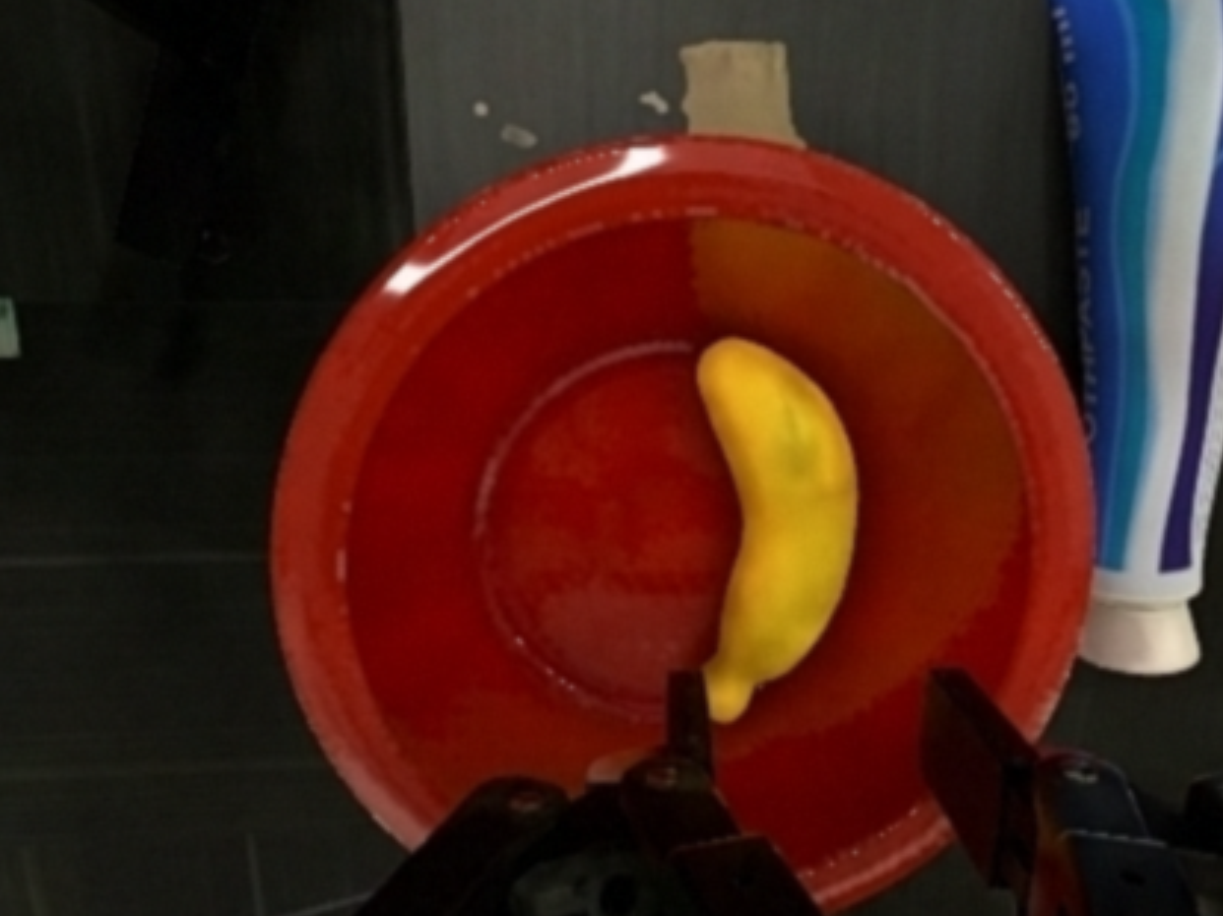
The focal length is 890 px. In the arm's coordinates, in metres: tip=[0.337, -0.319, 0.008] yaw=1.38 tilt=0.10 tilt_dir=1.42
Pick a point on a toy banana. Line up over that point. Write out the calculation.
Toy banana: pixel (784, 613)
Spot straight below the gripper: (748, 614)
Error right in the picture ~ 0.008 m
Error up in the picture ~ 0.002 m
Picture right, in the arm's axes = (cos(yaw), sin(yaw)) = (cos(1.38), sin(1.38)) = (0.190, 0.982)
Picture up, in the arm's axes = (-sin(yaw), cos(yaw)) = (-0.982, 0.190)
Move = error right * picture right + error up * picture up = 0.008 * (0.190, 0.982) + 0.002 * (-0.982, 0.190) = (0.000, 0.008) m
New position = tip + move = (0.337, -0.319) + (0.000, 0.008) = (0.337, -0.311) m
Length of the move = sqrt(0.000**2 + 0.008**2) = 0.008 m
Lined up to begin with (within 0.02 m)? 0.008 < 0.02, so yes
